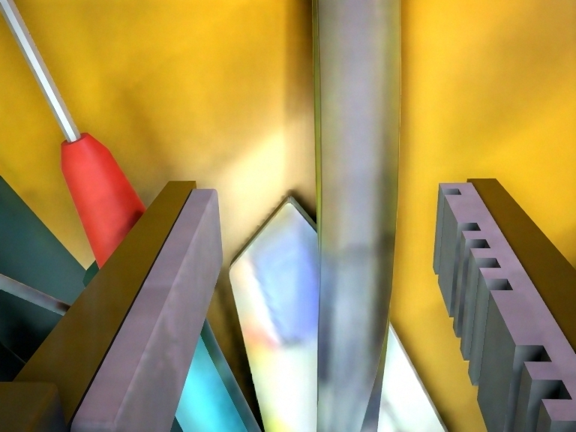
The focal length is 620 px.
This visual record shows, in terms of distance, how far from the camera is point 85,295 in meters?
0.055

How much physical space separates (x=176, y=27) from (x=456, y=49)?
0.133ft

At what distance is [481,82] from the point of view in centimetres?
9.1

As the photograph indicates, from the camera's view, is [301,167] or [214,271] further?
[301,167]

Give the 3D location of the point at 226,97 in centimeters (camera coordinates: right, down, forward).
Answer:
(-0.9, -1.8, 9.4)

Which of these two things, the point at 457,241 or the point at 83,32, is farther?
the point at 83,32

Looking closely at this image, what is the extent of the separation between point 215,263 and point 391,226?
29 mm

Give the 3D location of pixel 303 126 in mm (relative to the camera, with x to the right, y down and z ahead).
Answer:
(2, -14, 95)

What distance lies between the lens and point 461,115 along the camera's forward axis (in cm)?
9.3

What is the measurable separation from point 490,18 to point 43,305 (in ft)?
0.228

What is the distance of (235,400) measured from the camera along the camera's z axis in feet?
0.346

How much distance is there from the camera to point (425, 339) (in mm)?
110

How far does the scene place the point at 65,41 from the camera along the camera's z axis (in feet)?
0.301

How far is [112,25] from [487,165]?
60 mm

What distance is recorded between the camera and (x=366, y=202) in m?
0.092

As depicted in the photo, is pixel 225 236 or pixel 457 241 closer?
pixel 457 241

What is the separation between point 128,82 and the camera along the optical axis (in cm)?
9.4
